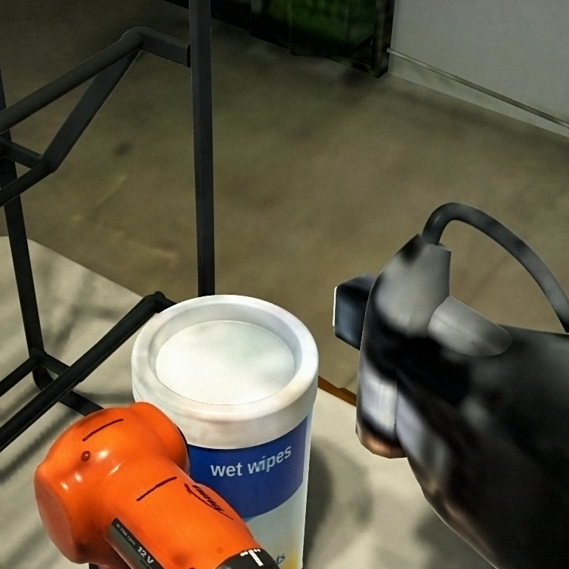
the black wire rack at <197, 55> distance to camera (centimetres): 59.2
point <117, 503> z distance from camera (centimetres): 51.1
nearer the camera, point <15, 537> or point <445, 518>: point <445, 518>
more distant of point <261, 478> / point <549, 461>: point <261, 478>
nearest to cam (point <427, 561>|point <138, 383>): point <138, 383>
